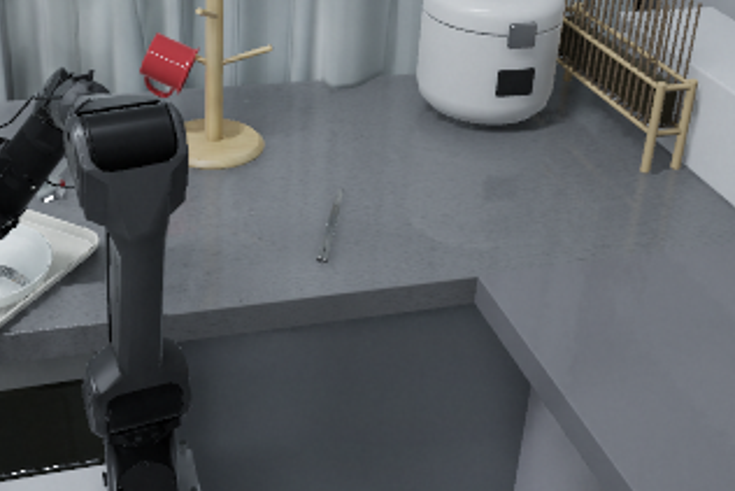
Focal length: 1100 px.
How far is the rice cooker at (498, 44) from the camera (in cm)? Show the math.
Physical size ≈ 21.1 cm
Edge pixels: (421, 37), (557, 50)
Apparent size = √((557 − 421)² + (50 − 37)²) = 137 px
Distance from the camera = focal length × physical size / apparent size = 1100 × 21.1 / 137 = 169.4 cm
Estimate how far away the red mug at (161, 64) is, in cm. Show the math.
Physical size ≈ 6.7 cm
Edge pixels: (144, 57), (188, 76)
Apparent size = √((188 − 144)² + (76 − 57)²) = 48 px
Distance from the camera = focal length × physical size / apparent size = 1100 × 6.7 / 48 = 153.5 cm
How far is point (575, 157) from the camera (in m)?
1.668
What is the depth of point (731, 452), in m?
1.099
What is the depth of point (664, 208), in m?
1.539
